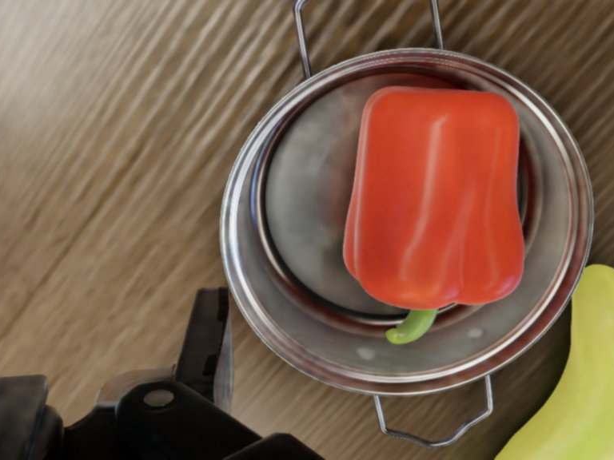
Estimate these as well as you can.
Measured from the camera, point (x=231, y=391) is 6 inches away.
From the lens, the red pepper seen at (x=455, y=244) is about 8 inches away.
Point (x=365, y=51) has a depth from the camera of 9 inches.
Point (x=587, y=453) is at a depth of 9 inches.
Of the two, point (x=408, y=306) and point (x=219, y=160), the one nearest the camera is point (x=408, y=306).
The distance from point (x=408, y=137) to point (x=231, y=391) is 3 inches.
